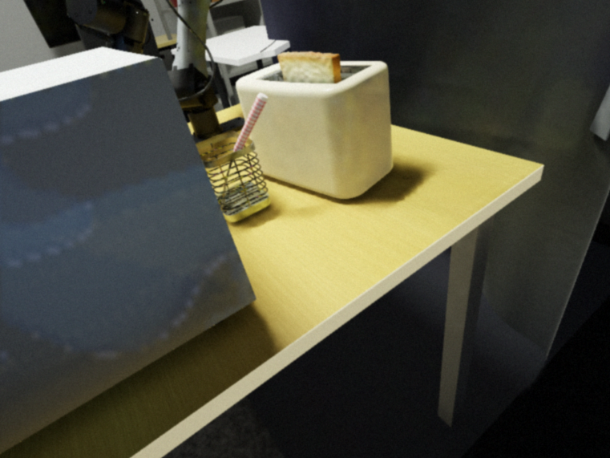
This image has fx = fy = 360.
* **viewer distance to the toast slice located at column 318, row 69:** 18 inches.
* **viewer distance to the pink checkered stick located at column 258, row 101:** 18 inches.
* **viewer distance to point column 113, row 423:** 12 inches.
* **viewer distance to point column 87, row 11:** 21 inches.
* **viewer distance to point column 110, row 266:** 11 inches.
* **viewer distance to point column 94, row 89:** 9 inches.
